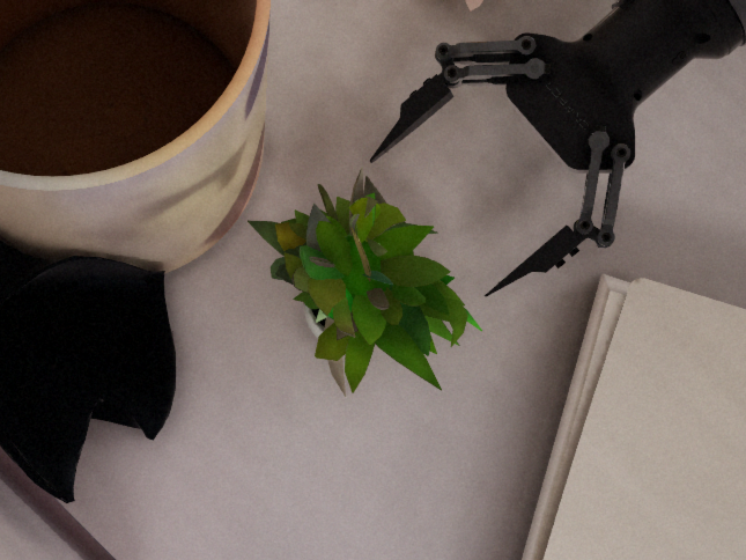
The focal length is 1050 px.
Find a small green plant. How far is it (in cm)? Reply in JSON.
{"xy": [349, 262], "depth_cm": 54.8}
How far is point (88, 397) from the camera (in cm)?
55.7
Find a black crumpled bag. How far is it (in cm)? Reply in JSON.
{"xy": [69, 330], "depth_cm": 56.5}
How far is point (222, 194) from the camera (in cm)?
55.0
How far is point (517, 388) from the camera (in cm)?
63.1
